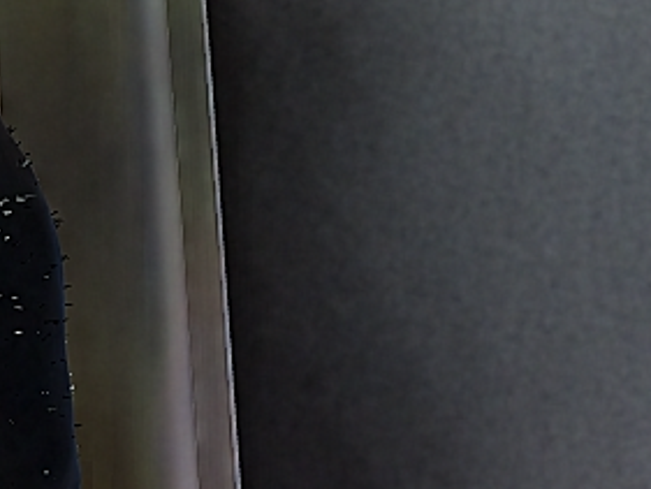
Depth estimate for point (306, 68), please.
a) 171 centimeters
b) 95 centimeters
b) 95 centimeters

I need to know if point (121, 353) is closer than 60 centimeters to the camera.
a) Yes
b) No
b) No

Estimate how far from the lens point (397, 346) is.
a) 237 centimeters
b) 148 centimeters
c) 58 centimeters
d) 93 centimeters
d) 93 centimeters

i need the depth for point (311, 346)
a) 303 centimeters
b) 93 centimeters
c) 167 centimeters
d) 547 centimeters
b) 93 centimeters

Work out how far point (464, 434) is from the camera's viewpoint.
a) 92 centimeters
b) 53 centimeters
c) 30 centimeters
a) 92 centimeters

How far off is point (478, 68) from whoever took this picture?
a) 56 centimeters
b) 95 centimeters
b) 95 centimeters

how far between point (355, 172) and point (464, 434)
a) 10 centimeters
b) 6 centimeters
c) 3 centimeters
b) 6 centimeters

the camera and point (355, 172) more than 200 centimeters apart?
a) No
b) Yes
a) No

